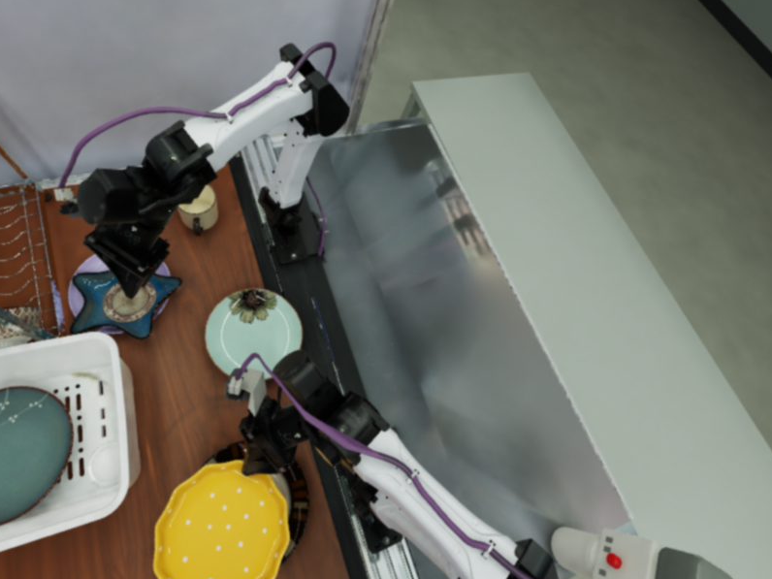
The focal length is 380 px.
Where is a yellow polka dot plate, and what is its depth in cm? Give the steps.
Position in the image: (213, 539)
Edge pixels: (164, 510), (278, 570)
Apparent size = √((278 - 164)² + (570 - 510)²) = 129 px
Physical size ≈ 19.2 cm
Distance = focal length × physical size / apparent size = 380 × 19.2 / 129 = 56.6 cm
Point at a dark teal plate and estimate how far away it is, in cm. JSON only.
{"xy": [13, 474], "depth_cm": 63.5}
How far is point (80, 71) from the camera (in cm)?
74.7
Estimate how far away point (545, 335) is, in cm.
102.3
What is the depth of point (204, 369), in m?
0.805
